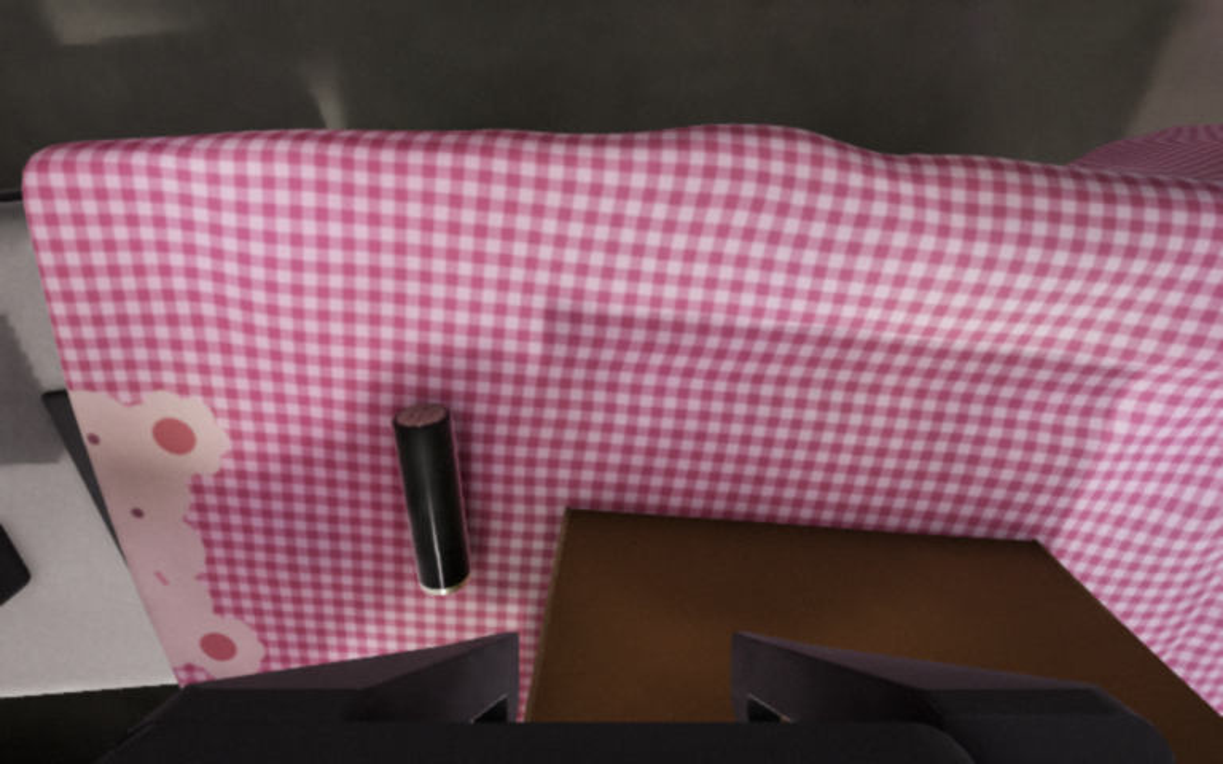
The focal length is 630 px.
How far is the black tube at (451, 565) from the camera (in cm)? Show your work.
Physical size ≈ 2.1 cm
Opposite edges: (417, 571), (471, 562)
Size in pixels = sqrt((471 - 417)^2 + (571 - 562)^2) = 55 px
Depth = focal length * physical size / size in pixels = 630 * 2.1 / 55 = 24.1 cm
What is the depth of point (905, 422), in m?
0.242
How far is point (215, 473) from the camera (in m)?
0.251
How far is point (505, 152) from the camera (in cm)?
20.6
